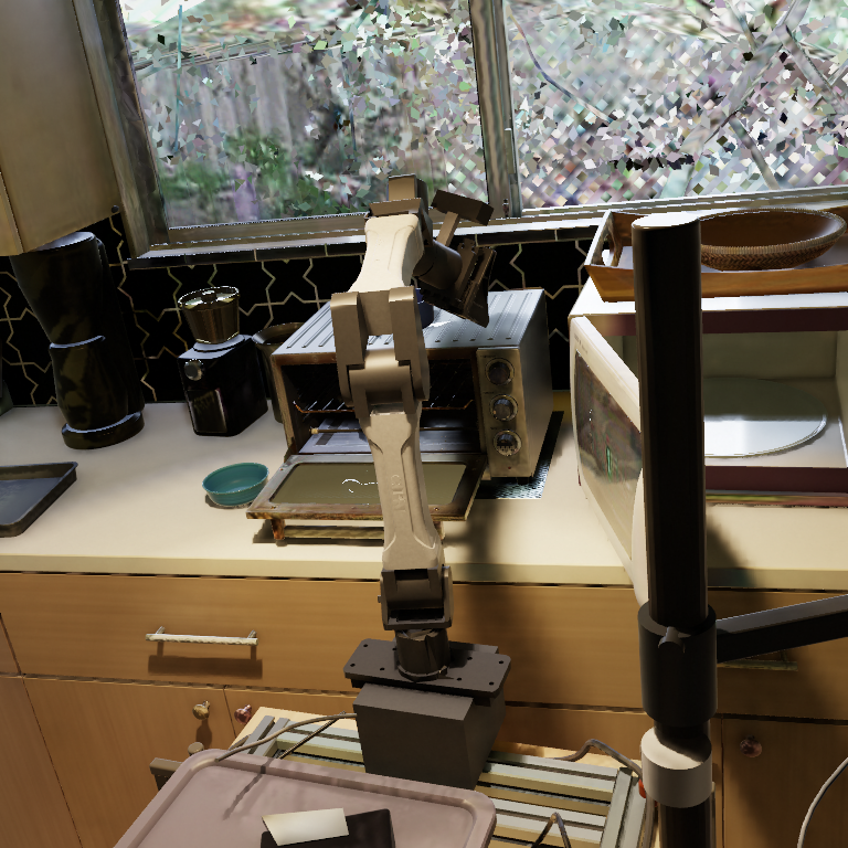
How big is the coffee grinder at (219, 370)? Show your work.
True size ≈ 29.8 cm
Edges: (200, 290), (236, 435)
Apparent size = √((236 − 200)² + (435 − 290)²) = 149 px
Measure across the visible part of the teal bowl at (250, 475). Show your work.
True size ≈ 10.6 cm
Edges: (206, 492), (268, 477)
Apparent size = √((268 − 206)² + (492 − 477)²) = 64 px
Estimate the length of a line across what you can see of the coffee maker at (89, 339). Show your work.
True size ≈ 16.0 cm
Edges: (48, 352), (125, 329)
Apparent size = √((125 − 48)² + (352 − 329)²) = 80 px
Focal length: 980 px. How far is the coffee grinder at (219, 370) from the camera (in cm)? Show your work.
Depth = focal length × true size ÷ apparent size = 980 × 29.8 ÷ 149 = 196.0 cm
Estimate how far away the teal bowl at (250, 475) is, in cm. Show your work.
Depth = focal length × true size ÷ apparent size = 980 × 10.6 ÷ 64 = 162.3 cm
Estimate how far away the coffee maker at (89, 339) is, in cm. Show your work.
Depth = focal length × true size ÷ apparent size = 980 × 16.0 ÷ 80 = 196.0 cm
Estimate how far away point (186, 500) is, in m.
1.733
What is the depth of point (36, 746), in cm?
182.1
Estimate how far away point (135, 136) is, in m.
2.038
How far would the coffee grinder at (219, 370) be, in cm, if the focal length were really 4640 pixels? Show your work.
Depth = focal length × true size ÷ apparent size = 4640 × 29.8 ÷ 149 = 928.0 cm
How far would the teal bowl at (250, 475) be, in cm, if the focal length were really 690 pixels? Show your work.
Depth = focal length × true size ÷ apparent size = 690 × 10.6 ÷ 64 = 114.3 cm
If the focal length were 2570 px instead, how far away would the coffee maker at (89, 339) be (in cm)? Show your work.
Depth = focal length × true size ÷ apparent size = 2570 × 16.0 ÷ 80 = 514.0 cm
